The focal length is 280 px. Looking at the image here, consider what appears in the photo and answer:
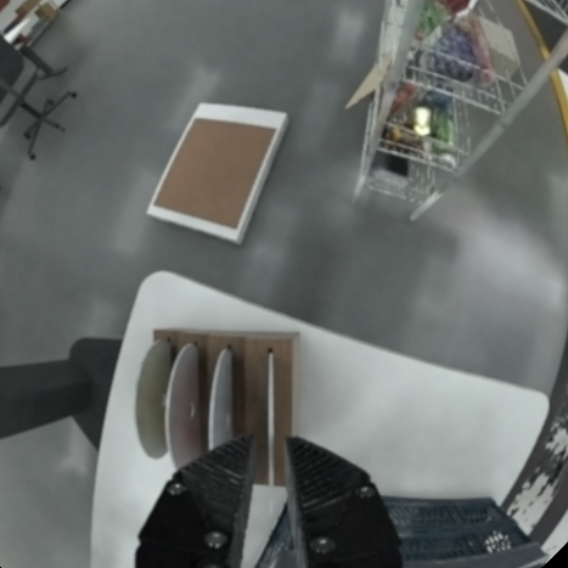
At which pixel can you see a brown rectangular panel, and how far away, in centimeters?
(193,178), 109.3 centimeters

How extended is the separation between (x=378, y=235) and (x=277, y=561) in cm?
105.0

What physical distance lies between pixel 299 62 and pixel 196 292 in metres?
1.468

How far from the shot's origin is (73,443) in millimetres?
1133

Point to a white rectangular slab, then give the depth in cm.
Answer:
[229, 116], 111.0 cm

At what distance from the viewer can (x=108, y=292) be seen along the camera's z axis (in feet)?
3.851

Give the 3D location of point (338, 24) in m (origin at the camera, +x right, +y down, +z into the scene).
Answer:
(0.363, -1.566, 1.175)

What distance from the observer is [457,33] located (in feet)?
1.163

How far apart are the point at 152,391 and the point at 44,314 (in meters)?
1.642

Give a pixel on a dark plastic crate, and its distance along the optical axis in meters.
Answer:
(434, 533), 0.187 meters

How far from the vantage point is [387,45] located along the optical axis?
110.6cm

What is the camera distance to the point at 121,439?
0.320 m

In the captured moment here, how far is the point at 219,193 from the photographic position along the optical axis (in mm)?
1069

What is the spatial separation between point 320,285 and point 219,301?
30.05 inches

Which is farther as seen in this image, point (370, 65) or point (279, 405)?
point (370, 65)

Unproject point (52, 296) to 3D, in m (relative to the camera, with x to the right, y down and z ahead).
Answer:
(-1.317, 0.100, 1.230)

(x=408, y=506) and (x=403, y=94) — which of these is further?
(x=403, y=94)

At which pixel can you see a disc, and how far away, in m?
(178, 432), 0.181 m

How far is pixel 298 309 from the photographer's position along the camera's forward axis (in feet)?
3.466

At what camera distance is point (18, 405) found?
1.533 feet
